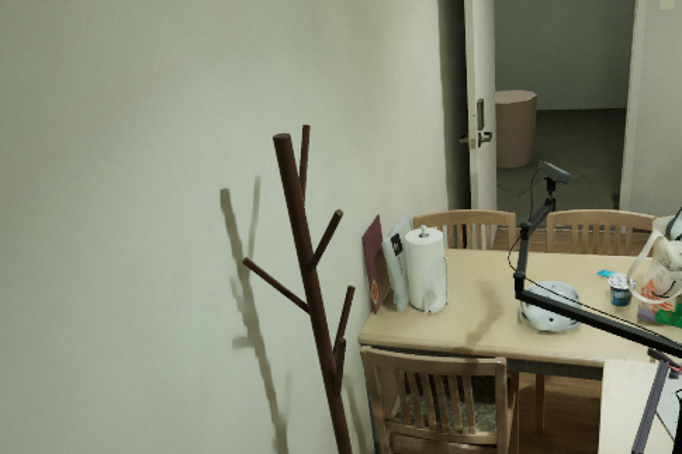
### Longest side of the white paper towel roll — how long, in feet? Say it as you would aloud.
One foot

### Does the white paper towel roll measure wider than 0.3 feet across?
Yes

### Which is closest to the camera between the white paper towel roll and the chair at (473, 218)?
The white paper towel roll

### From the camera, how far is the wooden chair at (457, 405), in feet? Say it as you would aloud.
Seven feet

